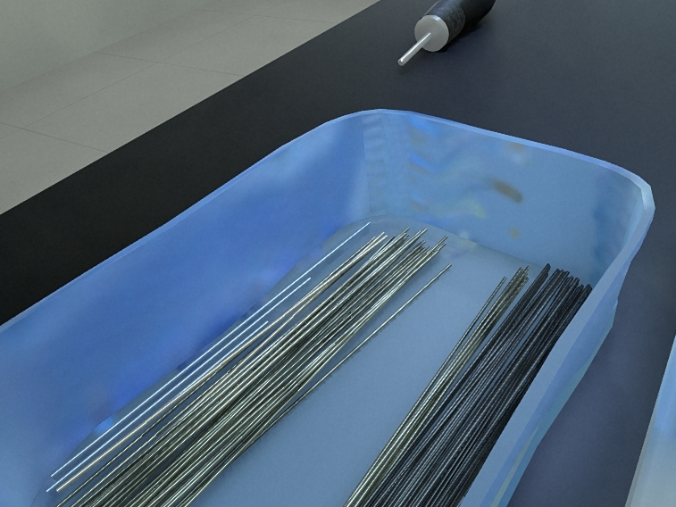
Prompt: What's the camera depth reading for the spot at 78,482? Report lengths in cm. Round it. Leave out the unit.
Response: 11

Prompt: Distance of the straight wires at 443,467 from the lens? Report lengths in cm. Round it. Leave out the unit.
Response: 10

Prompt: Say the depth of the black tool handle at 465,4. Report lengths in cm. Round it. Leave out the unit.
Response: 28

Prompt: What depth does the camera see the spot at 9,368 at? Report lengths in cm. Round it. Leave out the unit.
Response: 10

